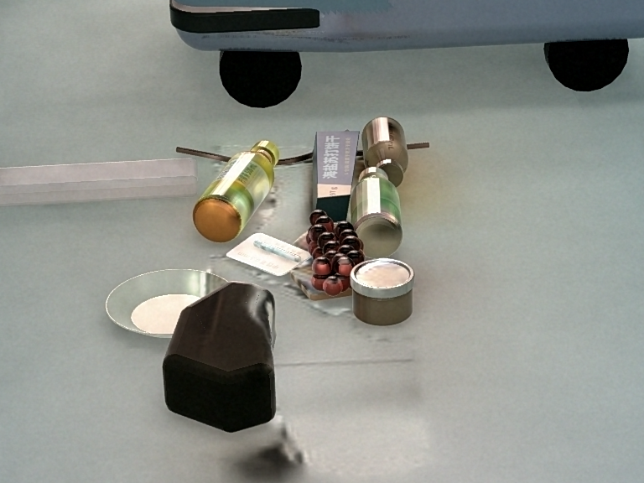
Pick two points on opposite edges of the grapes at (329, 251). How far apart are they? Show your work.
True span ~ 6.6 cm
Edges: (310, 254), (363, 248)
Span in the image = sqrt((363 - 310)**2 + (254 - 248)**2) = 53 px
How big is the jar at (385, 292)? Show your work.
True span ~ 6.9 cm
Edges: (352, 292), (413, 292)
Span in the image = 413 - 352 = 61 px
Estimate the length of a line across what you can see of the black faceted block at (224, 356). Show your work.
True span ~ 11.0 cm
Edges: (164, 356), (273, 356)
Span in the image = 273 - 164 = 109 px
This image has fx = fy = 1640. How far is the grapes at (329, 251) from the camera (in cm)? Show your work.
Distance = focal length * true span / span in the image = 1640 * 6.6 / 53 = 204.2 cm
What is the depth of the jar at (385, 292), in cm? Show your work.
Distance = focal length * true span / span in the image = 1640 * 6.9 / 61 = 185.5 cm
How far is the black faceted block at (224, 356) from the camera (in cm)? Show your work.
Distance = focal length * true span / span in the image = 1640 * 11.0 / 109 = 165.5 cm
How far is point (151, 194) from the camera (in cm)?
213.1
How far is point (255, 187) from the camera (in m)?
2.053
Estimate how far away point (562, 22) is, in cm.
229.1
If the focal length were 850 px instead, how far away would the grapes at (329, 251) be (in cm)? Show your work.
Distance = focal length * true span / span in the image = 850 * 6.6 / 53 = 105.8 cm
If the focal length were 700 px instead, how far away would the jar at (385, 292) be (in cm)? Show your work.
Distance = focal length * true span / span in the image = 700 * 6.9 / 61 = 79.2 cm
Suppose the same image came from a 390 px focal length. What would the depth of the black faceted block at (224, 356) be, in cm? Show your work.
Distance = focal length * true span / span in the image = 390 * 11.0 / 109 = 39.4 cm
